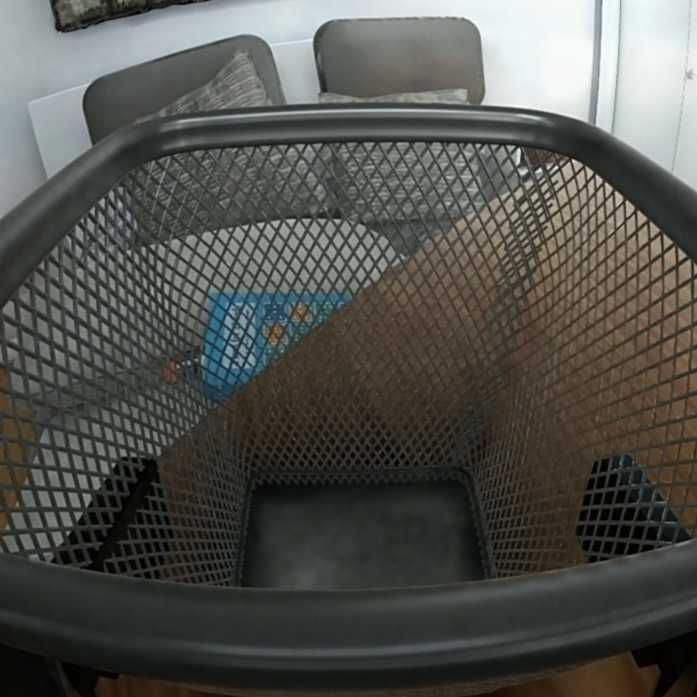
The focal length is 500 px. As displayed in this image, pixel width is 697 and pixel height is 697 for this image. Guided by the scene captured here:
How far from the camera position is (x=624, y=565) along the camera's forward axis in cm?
1.9

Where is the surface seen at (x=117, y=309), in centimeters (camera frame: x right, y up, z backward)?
(-4.1, 0.7, -8.2)

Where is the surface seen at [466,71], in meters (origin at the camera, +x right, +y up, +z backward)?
(0.433, 1.003, -1.580)

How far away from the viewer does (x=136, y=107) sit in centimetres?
126.0

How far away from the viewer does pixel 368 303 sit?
0.748ft

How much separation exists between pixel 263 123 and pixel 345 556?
11.1 centimetres

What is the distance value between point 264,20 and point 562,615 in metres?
1.88

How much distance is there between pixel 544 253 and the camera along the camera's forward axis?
26.5 centimetres

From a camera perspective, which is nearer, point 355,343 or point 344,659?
point 344,659

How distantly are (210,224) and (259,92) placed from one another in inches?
14.88

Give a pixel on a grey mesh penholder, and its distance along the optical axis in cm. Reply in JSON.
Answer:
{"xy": [415, 599], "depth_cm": 1.9}

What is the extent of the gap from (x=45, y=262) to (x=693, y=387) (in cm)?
22.6

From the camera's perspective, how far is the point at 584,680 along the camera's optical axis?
0.10m

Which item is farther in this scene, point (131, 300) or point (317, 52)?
point (317, 52)

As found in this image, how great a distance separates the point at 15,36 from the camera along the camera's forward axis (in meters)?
1.17

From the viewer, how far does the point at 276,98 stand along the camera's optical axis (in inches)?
55.26

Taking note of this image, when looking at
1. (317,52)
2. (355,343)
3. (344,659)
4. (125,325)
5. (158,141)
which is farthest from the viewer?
(317,52)

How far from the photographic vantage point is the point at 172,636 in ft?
0.06
